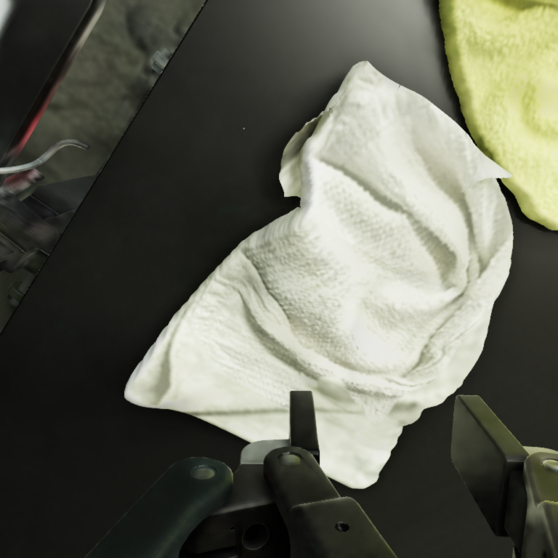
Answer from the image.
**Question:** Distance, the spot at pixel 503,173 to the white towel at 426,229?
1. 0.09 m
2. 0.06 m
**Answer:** 2. 0.06 m

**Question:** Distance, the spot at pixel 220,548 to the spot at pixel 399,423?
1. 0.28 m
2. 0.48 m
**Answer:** 1. 0.28 m

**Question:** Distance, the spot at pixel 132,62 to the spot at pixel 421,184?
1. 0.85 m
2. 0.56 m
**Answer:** 1. 0.85 m

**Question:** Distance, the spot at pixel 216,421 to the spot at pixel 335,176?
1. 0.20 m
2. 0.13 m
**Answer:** 1. 0.20 m

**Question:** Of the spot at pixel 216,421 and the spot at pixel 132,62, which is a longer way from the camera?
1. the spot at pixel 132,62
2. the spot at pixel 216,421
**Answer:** 1. the spot at pixel 132,62

